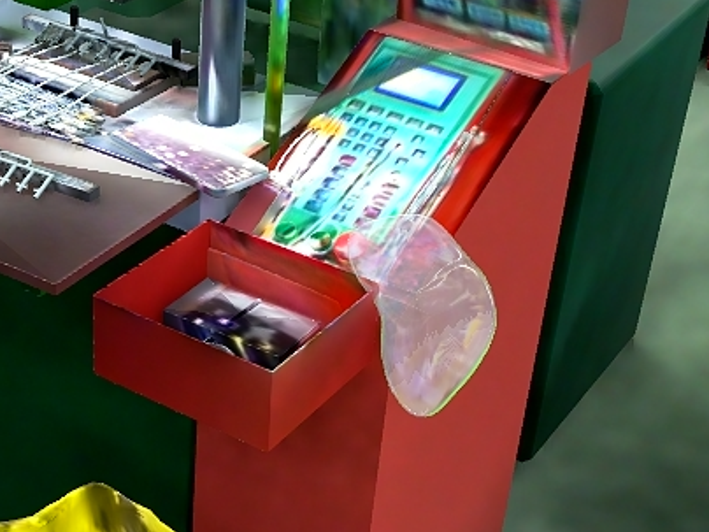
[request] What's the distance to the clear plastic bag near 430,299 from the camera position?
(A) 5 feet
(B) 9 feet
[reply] (A)
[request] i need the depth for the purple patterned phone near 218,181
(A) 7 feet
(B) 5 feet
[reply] (B)
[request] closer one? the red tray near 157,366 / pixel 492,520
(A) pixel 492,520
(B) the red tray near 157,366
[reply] (B)
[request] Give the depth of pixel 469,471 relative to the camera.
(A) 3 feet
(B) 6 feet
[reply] (B)
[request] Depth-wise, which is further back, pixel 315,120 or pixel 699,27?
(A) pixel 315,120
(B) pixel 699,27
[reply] (B)
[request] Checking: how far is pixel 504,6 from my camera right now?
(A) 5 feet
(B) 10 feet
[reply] (A)
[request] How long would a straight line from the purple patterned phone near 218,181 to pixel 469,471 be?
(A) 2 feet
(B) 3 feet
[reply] (A)
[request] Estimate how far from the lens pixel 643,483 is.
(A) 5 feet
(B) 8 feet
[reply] (B)
